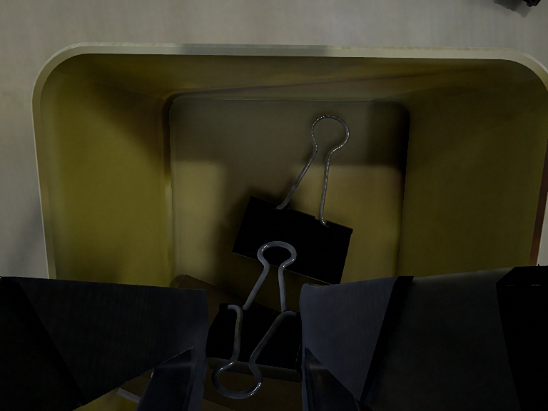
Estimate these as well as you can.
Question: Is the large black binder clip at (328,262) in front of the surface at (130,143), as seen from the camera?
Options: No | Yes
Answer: No

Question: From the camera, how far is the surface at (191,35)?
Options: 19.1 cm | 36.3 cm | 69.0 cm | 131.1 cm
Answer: 19.1 cm

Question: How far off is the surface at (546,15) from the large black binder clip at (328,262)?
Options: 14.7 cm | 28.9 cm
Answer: 14.7 cm

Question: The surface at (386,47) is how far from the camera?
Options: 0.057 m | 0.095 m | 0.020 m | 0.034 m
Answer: 0.095 m

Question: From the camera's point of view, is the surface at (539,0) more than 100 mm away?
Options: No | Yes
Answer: Yes

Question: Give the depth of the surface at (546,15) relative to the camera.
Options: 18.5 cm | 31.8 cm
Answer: 18.5 cm

